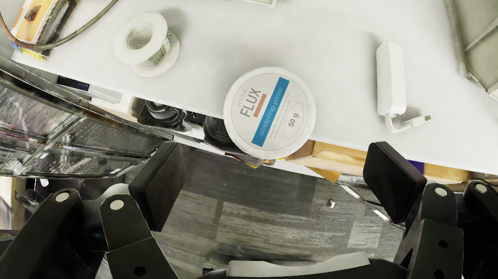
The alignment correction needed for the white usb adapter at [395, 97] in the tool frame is 103 mm right and 12 mm up.
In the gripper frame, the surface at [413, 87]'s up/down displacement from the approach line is 13 mm up.
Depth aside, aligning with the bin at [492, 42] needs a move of 264 mm right and 80 mm up.
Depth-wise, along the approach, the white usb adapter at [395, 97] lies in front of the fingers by 55 mm.
